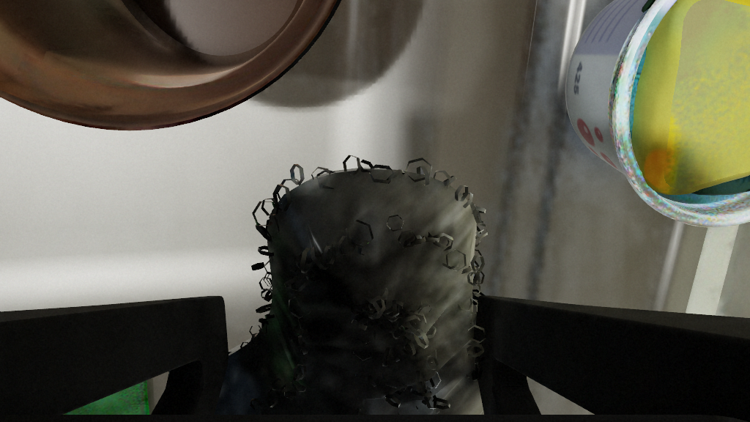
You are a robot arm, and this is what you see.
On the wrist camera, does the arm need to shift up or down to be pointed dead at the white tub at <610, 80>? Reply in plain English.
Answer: Up in the wrist-cam view.
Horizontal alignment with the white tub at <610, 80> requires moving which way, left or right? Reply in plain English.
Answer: Right.
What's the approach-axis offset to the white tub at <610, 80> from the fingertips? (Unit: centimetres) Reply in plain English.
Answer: About 9.8 centimeters, forward only.
